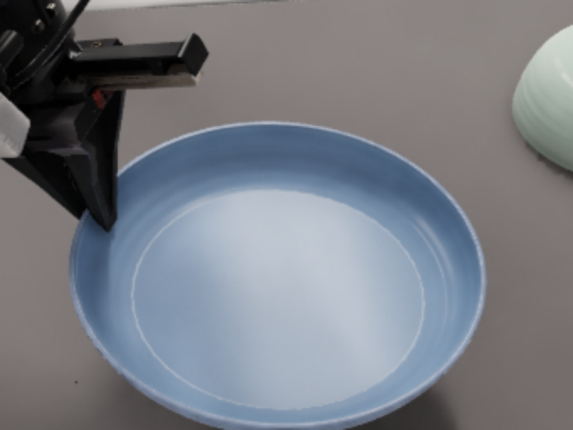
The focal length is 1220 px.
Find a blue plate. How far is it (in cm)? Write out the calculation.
Pixel: (217, 321)
Edges: (69, 278), (485, 278)
Span in pixels = 485 - 69 = 416 px
Actual span ~ 19.9 cm
Depth = focal length * actual span / span in pixels = 1220 * 19.9 / 416 = 58.4 cm
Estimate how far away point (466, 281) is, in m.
0.603
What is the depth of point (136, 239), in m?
0.606
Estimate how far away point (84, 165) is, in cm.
54.9
